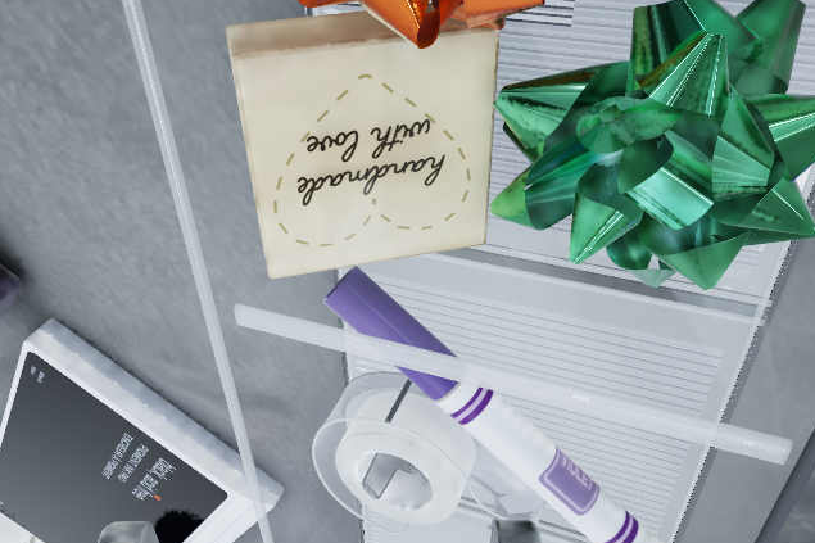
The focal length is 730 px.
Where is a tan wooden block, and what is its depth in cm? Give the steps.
Location: (379, 112)
Opposite edges: (246, 152), (494, 112)
Size in the image = sqrt((494 - 246)**2 + (152 - 112)**2) = 251 px
Real size ~ 5.1 cm
Distance = focal length * real size / size in the image = 730 * 5.1 / 251 = 14.8 cm
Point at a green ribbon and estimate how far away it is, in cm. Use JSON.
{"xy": [727, 152], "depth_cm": 12.5}
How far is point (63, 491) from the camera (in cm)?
36.8
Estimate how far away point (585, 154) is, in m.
0.154
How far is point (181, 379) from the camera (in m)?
0.283
